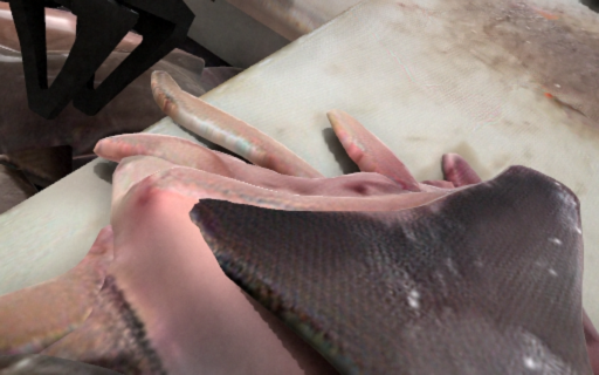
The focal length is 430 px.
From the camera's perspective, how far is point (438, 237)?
0.401 ft

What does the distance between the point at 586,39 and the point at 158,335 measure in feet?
1.308

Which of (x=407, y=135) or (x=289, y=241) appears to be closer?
(x=289, y=241)

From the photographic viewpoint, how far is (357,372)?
8.7 cm

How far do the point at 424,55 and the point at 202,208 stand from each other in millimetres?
213

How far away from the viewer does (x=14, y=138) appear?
0.871 ft

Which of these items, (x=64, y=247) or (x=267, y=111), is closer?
(x=64, y=247)

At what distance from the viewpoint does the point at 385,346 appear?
91 millimetres

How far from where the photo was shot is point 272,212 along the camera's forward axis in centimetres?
12.1

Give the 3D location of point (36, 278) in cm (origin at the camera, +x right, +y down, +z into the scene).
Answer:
(-8.5, 2.9, 13.9)

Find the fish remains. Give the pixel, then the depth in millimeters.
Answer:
(463, 258), 117 millimeters

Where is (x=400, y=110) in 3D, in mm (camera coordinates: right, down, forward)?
(56, -43, 238)

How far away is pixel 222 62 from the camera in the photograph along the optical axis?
0.411 m

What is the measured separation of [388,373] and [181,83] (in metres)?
0.272

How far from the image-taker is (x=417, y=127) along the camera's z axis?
0.233 meters

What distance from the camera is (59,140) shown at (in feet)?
0.912

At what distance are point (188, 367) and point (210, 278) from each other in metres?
0.022

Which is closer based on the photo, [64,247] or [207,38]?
[64,247]
